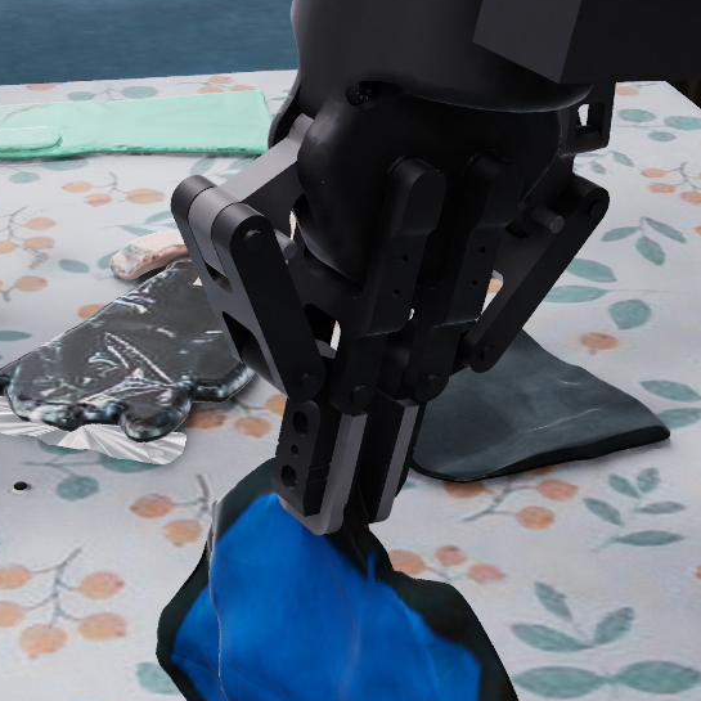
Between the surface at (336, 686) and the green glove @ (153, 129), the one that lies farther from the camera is the green glove @ (153, 129).
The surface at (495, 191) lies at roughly 0.441 m from the camera.
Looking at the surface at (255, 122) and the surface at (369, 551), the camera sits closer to the surface at (369, 551).
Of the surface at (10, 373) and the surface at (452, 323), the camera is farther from the surface at (10, 373).
